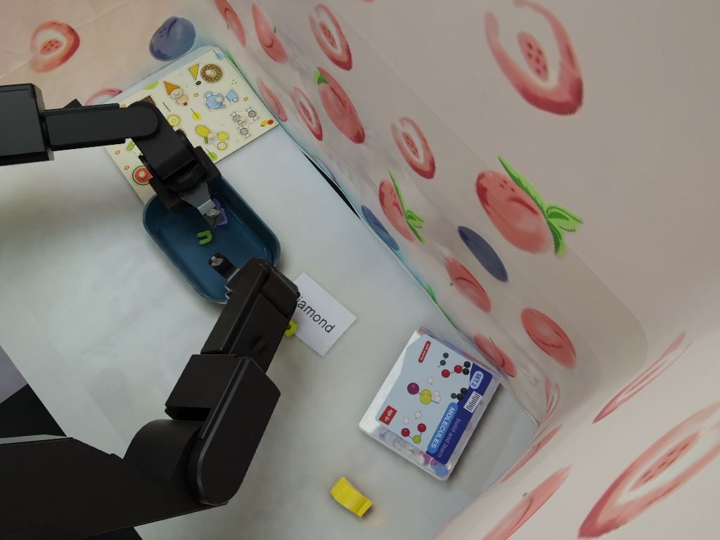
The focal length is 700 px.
Question: If I'm looking through this camera, how far away is the yellow block seen at (349, 501), in m? A rough figure will do. Leave out the unit.
Answer: 1.08

Question: Of the two, the spot at (251, 110) and the plastic box seen at (418, 394), which is closest to the camera?
Answer: plastic box seen at (418, 394)

Question: Straight-line distance, the plastic box seen at (418, 394) to the wooden puzzle board seen at (223, 119), in m? A rough figure will do. Leave out the unit.
Answer: 0.64

Question: Where along the depth axis is the white diamond word card seen at (316, 324), counting from the camera, in m? A rough figure will do. Leave out the unit.
Answer: 1.20

Question: Give me the range from the camera to the wooden puzzle board seen at (223, 119). Give it in m. A rough figure will do. Leave out the unit.
Answer: 1.34

Question: Determine whether the spot at (204, 495) or the spot at (305, 450) is closer to the camera.
Answer: spot at (204, 495)

Question: What is the distance between the camera and the spot at (80, 427), in m? A rough figure will do. Leave out the unit.
Answer: 1.13

Question: How far from the camera would you say the spot at (224, 234) is, in m? A rough figure will do. Leave out the unit.
Answer: 1.25

